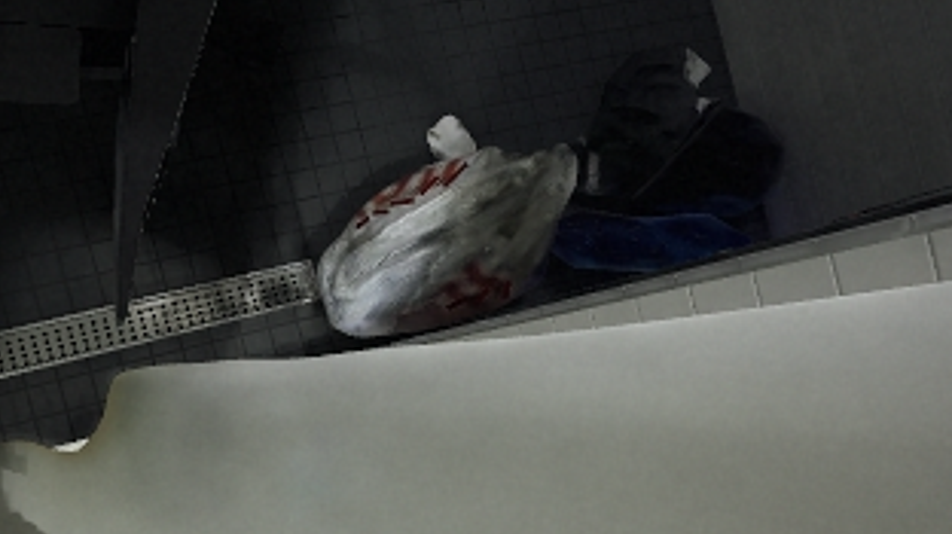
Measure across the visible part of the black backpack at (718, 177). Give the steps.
True span: about 18.9 cm
Opposite edges: (677, 150), (758, 204)
Span in the image = sqrt((758 - 677)^2 + (204 - 150)^2) = 97 px
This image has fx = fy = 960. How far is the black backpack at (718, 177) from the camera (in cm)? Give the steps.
Depth = focal length * true span / span in the image = 960 * 18.9 / 97 = 187.1 cm
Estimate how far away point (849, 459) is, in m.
0.127
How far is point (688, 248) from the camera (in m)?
1.672
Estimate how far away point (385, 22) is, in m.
1.747
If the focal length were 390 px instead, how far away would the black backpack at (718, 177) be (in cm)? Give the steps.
Depth = focal length * true span / span in the image = 390 * 18.9 / 97 = 76.0 cm
